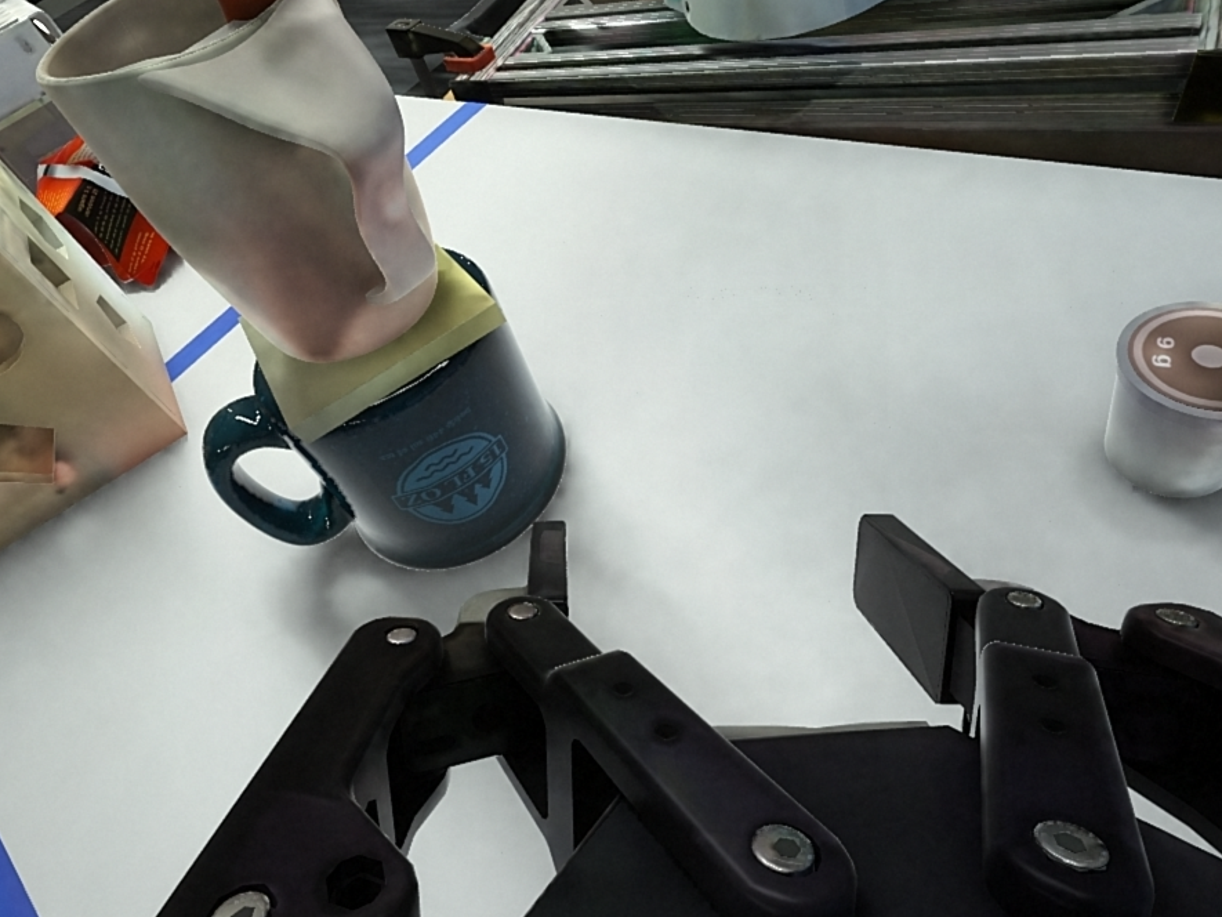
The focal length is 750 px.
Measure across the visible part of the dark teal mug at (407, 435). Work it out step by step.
Physical size ≈ 12.8 cm
Endpoints: (254, 527), (527, 365)
Apparent size = √((527 − 254)² + (527 − 365)²) = 317 px
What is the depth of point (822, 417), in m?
0.301
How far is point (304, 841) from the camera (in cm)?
7.6
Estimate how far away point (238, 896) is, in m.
0.069
